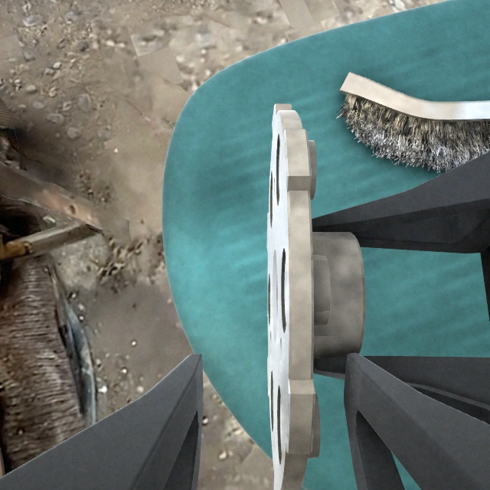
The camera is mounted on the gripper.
Straight-line range from the fingertips to the metal hub plate at (330, 313): 3.3 centimeters.
The planar move that aligns the end effector with point (449, 125) is 13.6 centimeters right and 0.8 centimeters up.
For a straight-on approach to point (414, 188), shift the end effector 4.6 centimeters right and 3.2 centimeters up.
Along the tool axis, point (414, 188) sits beyond the tool tip by 5.3 centimeters.
The planar move that aligns the end effector with point (465, 136) is 14.5 centimeters right and 0.3 centimeters up.
